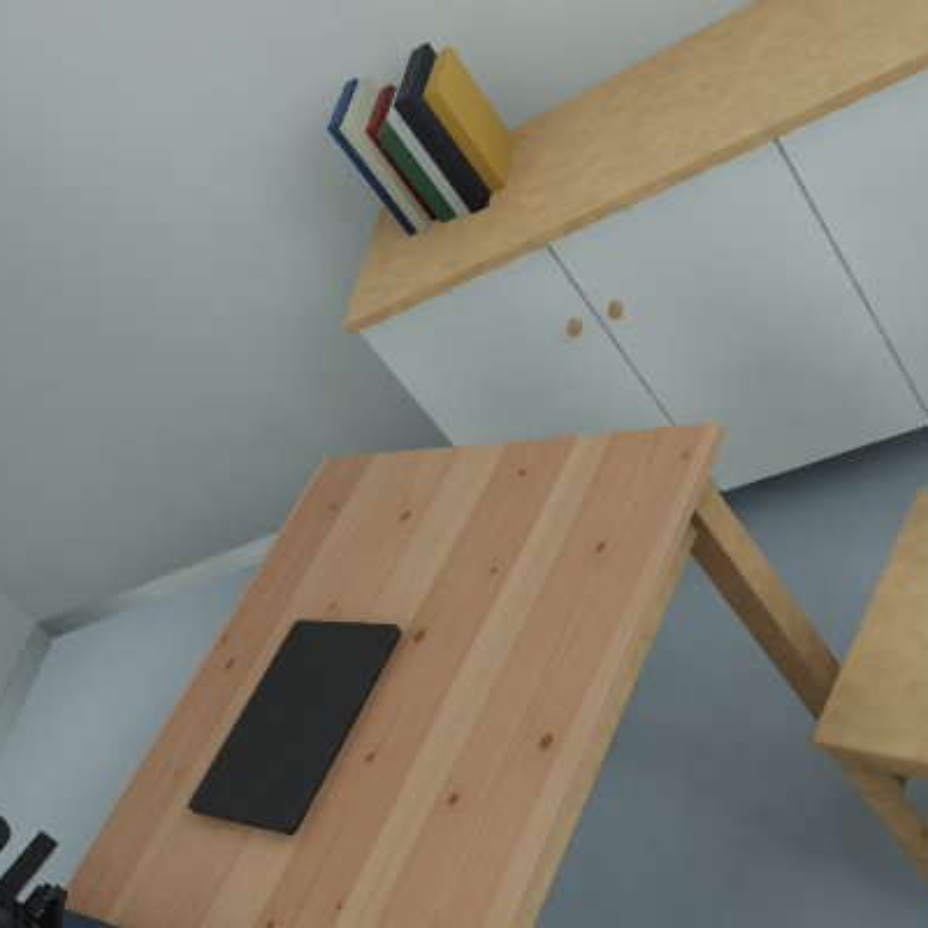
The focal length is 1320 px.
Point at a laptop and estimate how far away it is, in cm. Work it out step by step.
Pixel: (270, 762)
Opposite edges: (239, 823), (347, 621)
Size in the image = √((347 - 239)² + (823 - 621)²) = 229 px
True size ≈ 30.5 cm
Distance from the camera = focal length · true size / size in the image = 1320 · 30.5 / 229 = 175.8 cm
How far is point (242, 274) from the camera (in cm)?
290.3
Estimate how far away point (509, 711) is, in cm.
151.0
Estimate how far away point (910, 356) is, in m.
2.210
